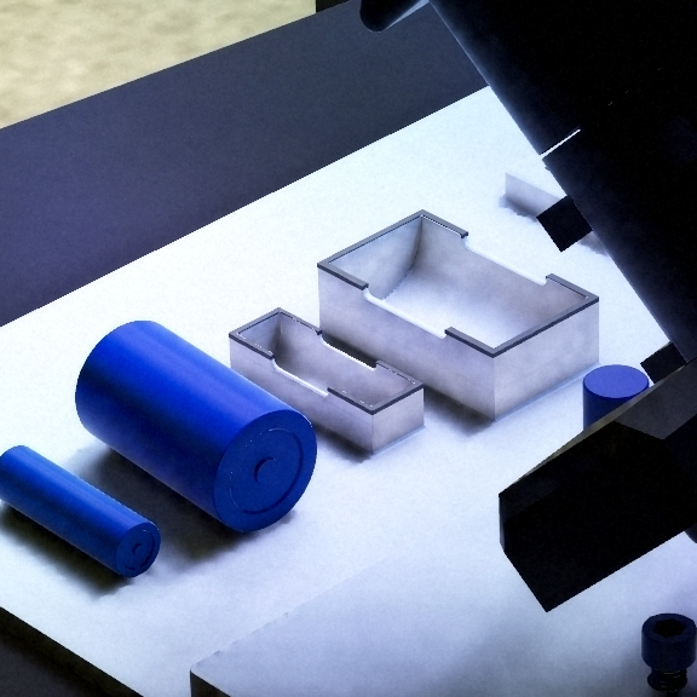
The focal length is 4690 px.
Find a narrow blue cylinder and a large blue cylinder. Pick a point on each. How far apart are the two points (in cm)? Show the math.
Narrow blue cylinder: pixel (126, 536), depth ~ 114.2 cm
Large blue cylinder: pixel (171, 408), depth ~ 116.1 cm
Gap across the image ~ 3.3 cm
Depth gap = 116.1 - 114.2 = 1.9 cm
Total distance = sqrt(gap across the image**2 + depth gap**2) = sqrt(3.3**2 + 1.9**2) = 3.8 cm
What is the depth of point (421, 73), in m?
1.37
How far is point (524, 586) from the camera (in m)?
1.11
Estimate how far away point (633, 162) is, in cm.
104.3
